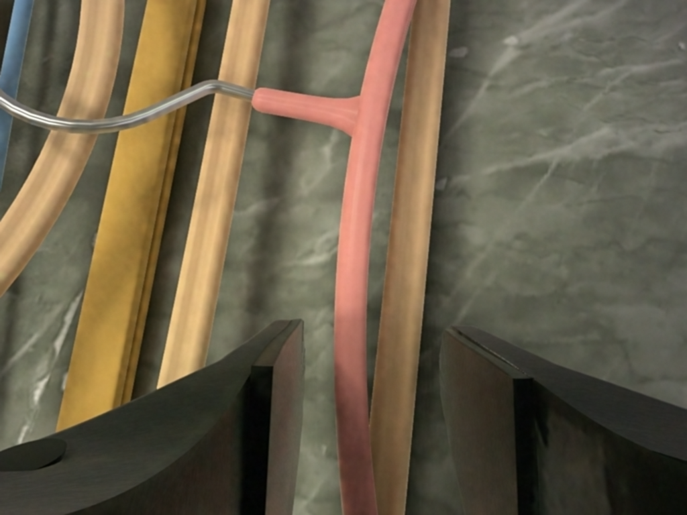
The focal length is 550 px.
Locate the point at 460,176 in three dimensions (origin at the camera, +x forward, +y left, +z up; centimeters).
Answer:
(13.7, -2.9, 2.0)

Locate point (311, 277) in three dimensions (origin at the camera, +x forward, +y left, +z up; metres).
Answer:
(0.138, 0.008, -0.005)

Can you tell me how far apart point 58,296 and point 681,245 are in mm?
155

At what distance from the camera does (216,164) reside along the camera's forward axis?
0.422 ft

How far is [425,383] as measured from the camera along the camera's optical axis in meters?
0.127

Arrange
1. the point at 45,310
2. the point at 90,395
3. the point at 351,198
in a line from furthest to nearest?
the point at 45,310 > the point at 90,395 > the point at 351,198

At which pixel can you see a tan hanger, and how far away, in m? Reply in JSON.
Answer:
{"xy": [400, 275], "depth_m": 0.117}

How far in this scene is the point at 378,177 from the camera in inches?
5.54

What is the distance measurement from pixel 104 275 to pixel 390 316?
2.83 inches

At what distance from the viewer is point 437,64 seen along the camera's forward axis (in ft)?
0.415

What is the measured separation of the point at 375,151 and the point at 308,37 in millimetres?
63

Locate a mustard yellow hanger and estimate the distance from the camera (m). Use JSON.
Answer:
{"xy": [109, 306], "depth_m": 0.134}

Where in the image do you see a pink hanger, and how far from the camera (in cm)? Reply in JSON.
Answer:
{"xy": [387, 52], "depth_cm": 11.3}

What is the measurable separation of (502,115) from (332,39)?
0.052m

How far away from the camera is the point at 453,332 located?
0.105 meters

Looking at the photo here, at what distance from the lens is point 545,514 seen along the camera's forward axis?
0.211 ft

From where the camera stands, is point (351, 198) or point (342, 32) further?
point (342, 32)

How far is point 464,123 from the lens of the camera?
5.51 inches

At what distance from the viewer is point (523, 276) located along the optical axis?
0.129 meters

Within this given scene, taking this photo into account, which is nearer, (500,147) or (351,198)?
(351,198)
